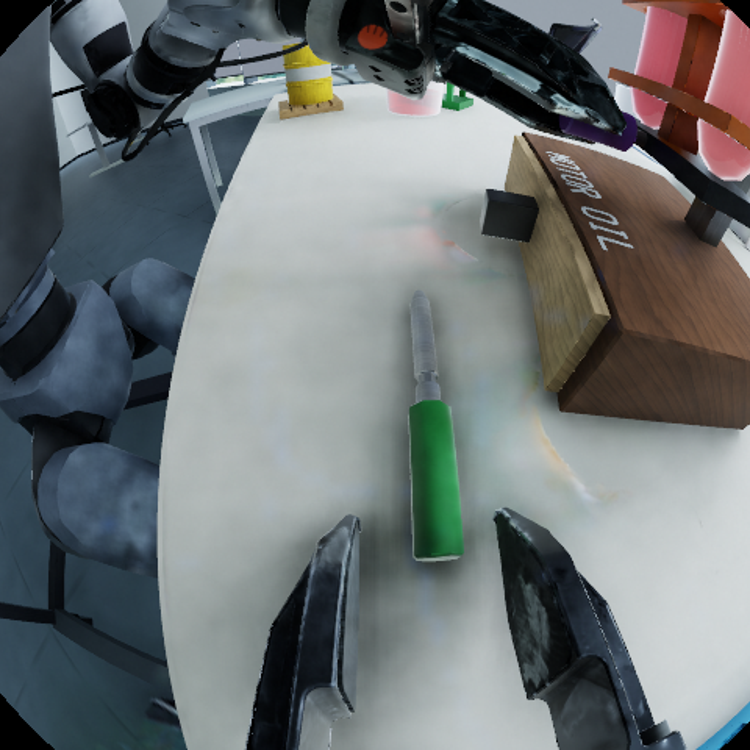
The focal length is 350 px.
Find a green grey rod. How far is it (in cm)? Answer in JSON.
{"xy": [428, 455], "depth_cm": 9.3}
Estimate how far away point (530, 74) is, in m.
0.08
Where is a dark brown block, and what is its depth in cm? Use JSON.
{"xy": [674, 319], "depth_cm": 8.0}
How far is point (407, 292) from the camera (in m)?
0.15
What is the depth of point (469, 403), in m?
0.12
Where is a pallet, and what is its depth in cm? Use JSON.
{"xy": [285, 111], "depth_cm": 33.0}
